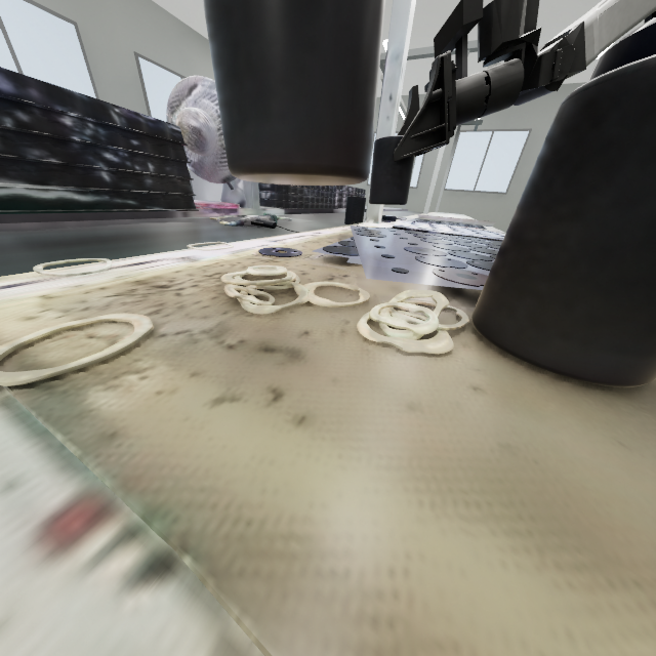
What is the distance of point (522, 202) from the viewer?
0.335 feet

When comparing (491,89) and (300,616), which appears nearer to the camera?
(300,616)

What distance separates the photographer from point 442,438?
0.221 ft

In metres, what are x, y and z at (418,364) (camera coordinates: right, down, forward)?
(0.038, 0.015, 0.098)

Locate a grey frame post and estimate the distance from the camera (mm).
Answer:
(399,10), 533 mm

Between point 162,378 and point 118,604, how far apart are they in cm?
5.5

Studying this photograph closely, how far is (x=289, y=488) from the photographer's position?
0.053 metres

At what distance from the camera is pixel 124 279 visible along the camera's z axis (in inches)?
6.18

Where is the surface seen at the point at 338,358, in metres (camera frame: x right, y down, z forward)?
(0.005, 0.013, 0.098)

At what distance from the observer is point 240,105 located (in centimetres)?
8.7

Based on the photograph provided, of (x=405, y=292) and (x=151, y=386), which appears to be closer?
(x=151, y=386)

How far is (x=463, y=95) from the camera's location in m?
0.355

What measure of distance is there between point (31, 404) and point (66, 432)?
0.019m

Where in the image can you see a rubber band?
(139,325)

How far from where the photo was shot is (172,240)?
15.89 inches

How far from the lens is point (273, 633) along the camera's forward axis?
35mm

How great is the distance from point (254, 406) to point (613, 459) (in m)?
0.105

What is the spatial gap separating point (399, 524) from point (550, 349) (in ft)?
0.305
